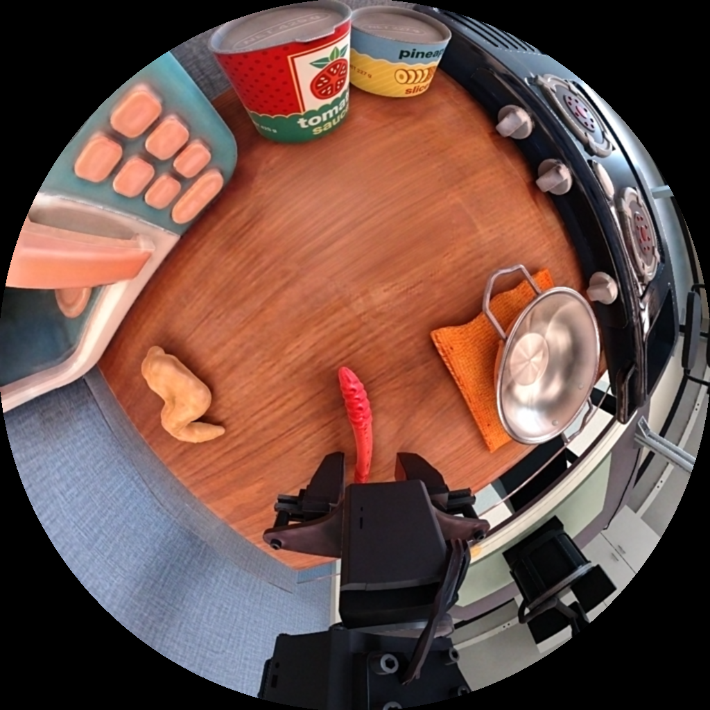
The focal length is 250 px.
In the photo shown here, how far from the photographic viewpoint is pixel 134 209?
69 mm

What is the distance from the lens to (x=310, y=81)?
0.060m

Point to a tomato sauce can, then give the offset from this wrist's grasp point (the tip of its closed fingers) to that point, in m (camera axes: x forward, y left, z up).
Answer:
(304, 89), offset (-0.080, 0.034, 0.193)

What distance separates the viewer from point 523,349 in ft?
0.452

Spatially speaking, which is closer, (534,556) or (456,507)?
(456,507)

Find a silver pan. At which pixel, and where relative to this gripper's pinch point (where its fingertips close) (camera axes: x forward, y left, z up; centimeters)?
(564, 324), offset (-1.9, -13.4, 9.0)

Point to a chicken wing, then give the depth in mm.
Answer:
(160,369), 117 mm

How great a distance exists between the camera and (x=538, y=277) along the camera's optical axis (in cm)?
12.7

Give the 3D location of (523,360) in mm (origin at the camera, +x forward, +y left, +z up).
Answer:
(140, -114, -4)

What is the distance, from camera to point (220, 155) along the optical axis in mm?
84

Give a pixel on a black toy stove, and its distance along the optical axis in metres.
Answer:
(631, 322), 0.104 metres

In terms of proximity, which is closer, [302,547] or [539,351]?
[302,547]

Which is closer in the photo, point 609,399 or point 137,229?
point 137,229

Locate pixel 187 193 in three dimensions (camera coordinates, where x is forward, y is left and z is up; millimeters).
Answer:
(90, 90, 87)

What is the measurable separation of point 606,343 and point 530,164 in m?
0.171

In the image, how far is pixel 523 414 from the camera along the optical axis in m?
0.138

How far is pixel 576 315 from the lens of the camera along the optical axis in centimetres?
11.5

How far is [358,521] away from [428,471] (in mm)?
65

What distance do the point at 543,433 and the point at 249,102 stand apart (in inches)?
10.37

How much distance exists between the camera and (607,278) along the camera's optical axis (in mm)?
105
